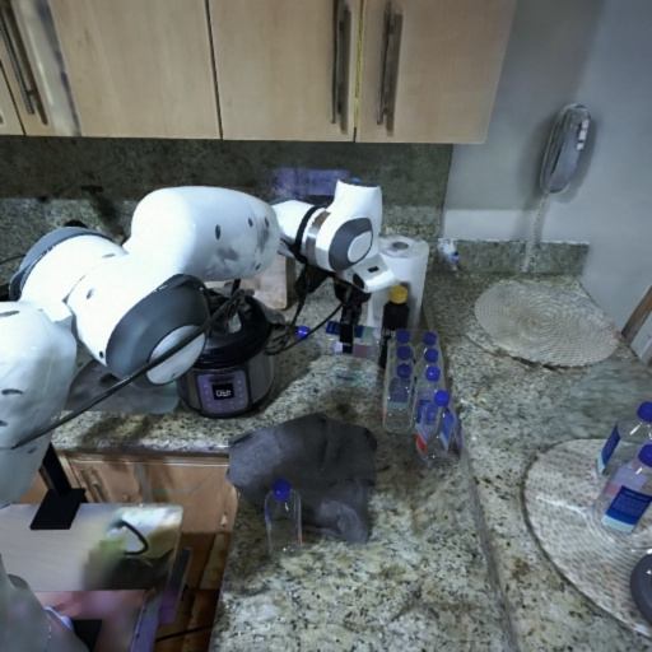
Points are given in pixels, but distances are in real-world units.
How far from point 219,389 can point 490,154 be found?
3.123ft

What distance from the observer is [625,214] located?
1.403 m

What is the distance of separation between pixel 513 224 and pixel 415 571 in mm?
1018

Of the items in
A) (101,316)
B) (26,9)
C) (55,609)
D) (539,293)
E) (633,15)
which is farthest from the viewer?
(539,293)

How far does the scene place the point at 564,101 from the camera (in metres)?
1.230

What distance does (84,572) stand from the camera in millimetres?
844

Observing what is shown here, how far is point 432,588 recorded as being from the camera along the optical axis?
0.836 metres

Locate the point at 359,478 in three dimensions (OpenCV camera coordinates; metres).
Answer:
(0.068, 0.308, 0.970)

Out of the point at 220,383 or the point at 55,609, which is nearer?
the point at 55,609

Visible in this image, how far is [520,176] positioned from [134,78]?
1.009 metres

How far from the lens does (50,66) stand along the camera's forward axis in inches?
36.21

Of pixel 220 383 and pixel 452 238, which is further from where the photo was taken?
pixel 452 238

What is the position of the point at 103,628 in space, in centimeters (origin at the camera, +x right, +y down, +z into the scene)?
(-35.1, 47.7, 75.7)

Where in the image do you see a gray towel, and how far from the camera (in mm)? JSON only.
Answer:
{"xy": [313, 446], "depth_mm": 1053}

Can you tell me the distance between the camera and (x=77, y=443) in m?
1.090

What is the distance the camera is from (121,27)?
0.878 m

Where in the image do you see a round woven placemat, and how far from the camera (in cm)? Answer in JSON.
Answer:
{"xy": [569, 329], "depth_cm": 125.8}

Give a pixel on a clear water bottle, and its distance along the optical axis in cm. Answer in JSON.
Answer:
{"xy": [283, 543], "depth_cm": 83.9}

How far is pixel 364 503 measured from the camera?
3.111 feet

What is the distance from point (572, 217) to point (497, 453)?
843mm
